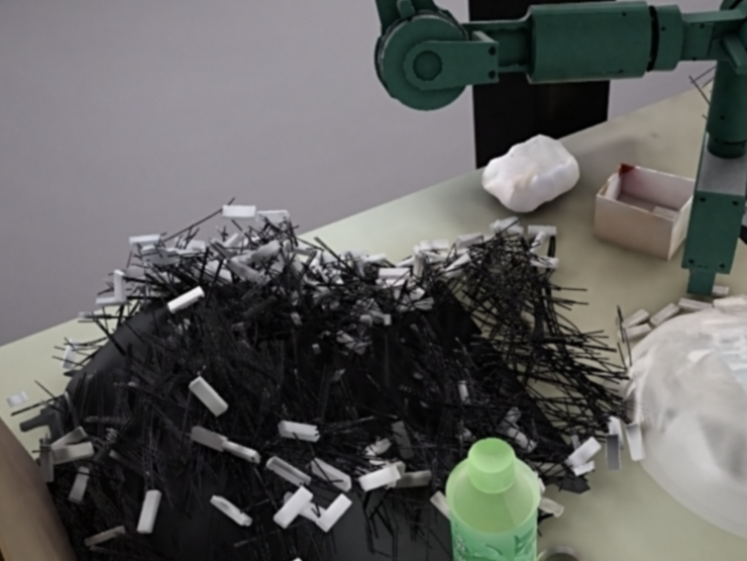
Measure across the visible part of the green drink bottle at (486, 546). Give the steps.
Actual size ≈ 5.9 cm
Edges: (453, 546), (535, 546)
Apparent size = 535 - 453 = 82 px
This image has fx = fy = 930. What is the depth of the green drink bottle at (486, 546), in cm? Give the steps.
Distance from the camera = focal length * actual size / apparent size = 930 * 5.9 / 82 = 66.9 cm
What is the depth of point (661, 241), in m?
1.01
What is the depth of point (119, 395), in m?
0.87
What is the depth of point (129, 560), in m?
0.73
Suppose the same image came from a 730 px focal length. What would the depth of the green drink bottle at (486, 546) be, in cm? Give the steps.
Distance from the camera = focal length * actual size / apparent size = 730 * 5.9 / 82 = 52.5 cm
